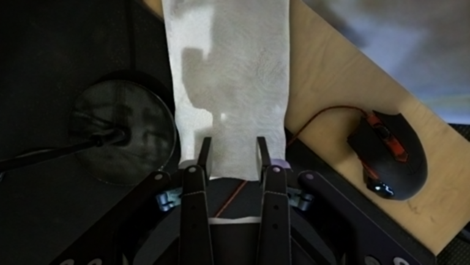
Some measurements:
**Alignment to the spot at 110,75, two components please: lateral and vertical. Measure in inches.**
For a straight-on approach to the spot at 110,75, shift the end effector 5.9 inches to the left and 1.6 inches up.

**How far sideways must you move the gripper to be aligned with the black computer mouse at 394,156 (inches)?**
The arm's lateral step to align the jaws with the black computer mouse at 394,156 is 7.0 inches to the right.

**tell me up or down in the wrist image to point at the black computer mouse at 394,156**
In image space, the end effector points at the black computer mouse at 394,156 after moving down.

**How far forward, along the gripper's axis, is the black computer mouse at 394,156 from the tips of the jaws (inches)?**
Measured along the approach axis, the fingertips are short of the black computer mouse at 394,156 by 1.1 inches.

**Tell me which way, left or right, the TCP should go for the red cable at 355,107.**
To reach the red cable at 355,107, the hand has to go right.

